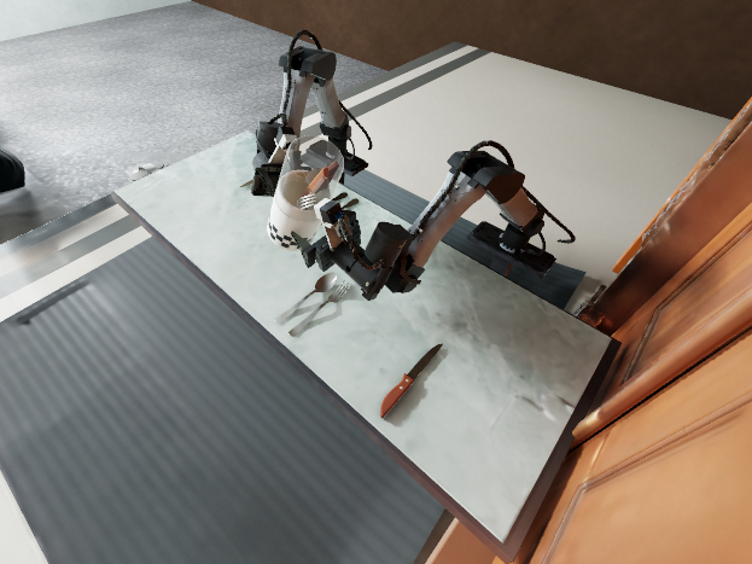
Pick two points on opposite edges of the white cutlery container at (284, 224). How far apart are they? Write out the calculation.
True size ≈ 10.4 cm
Edge pixels: (269, 216), (312, 240)
Apparent size = √((312 - 269)² + (240 - 216)²) = 49 px
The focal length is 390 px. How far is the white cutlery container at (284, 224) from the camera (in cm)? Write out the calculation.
Distance from the camera = focal length · true size / apparent size = 390 · 10.4 / 49 = 82.8 cm
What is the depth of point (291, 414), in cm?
103.7
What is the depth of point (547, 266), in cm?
97.5
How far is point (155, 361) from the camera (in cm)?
113.8
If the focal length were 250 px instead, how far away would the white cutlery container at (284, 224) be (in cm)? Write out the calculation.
Distance from the camera = focal length · true size / apparent size = 250 · 10.4 / 49 = 53.1 cm
